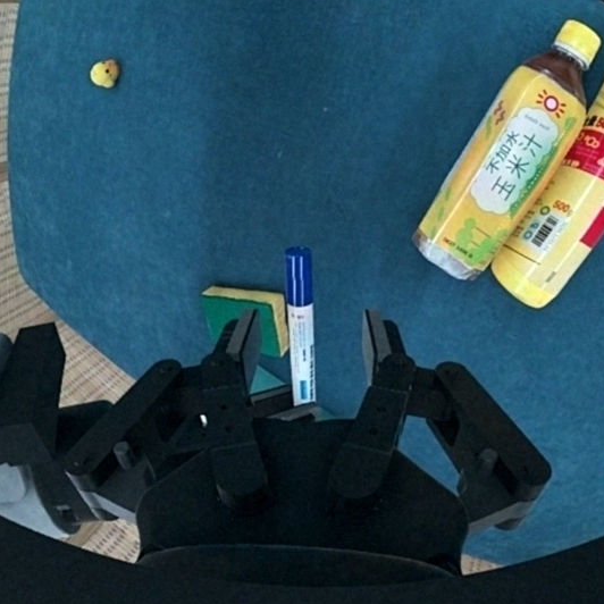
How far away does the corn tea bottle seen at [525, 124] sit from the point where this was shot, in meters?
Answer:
Approximately 0.196 meters.
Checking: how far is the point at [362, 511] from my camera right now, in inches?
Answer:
Approximately 3.2 inches.
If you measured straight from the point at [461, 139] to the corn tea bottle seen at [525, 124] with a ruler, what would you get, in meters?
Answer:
Approximately 0.074 meters.
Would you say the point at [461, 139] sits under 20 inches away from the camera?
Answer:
Yes.
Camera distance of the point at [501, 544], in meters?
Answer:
Approximately 0.456 meters.
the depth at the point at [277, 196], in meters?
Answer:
Approximately 0.361 meters.
